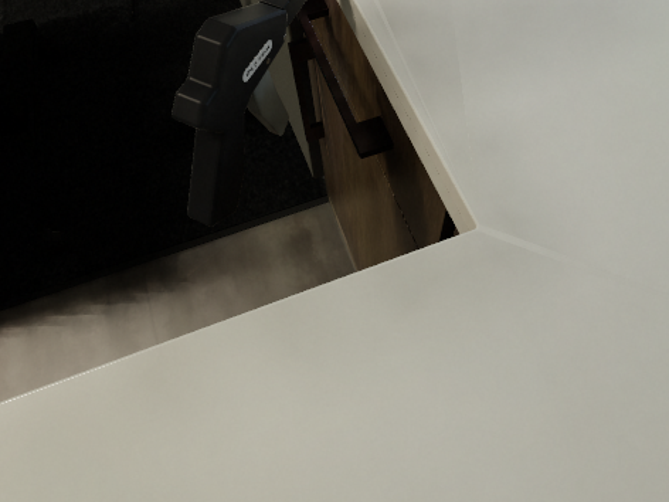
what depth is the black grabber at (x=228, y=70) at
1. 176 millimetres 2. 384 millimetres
2.
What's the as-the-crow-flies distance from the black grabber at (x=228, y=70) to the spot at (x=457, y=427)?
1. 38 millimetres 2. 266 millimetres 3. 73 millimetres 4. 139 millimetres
2.
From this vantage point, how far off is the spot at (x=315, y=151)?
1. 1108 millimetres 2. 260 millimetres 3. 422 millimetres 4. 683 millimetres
1.
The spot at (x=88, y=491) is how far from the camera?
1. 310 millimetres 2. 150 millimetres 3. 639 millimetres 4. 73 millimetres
1.
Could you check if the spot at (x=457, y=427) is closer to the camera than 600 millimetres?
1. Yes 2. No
1.
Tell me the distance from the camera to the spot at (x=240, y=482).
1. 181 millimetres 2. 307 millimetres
2.
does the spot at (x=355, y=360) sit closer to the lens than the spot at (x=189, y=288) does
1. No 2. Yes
2.
